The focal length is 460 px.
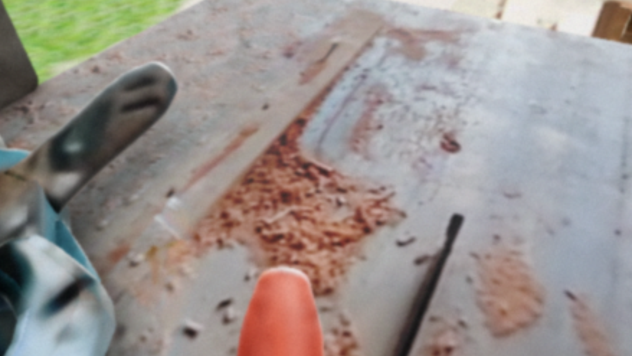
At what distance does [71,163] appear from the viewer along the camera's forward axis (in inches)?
9.85

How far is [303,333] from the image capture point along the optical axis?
106 mm

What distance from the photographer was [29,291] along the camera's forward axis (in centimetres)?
18.5

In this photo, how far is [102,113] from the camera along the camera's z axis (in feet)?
0.89

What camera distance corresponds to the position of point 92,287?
189mm

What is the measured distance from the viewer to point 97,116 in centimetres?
26.8

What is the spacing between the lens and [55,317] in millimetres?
177

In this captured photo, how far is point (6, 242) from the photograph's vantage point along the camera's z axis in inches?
8.02

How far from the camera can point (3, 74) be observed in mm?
367
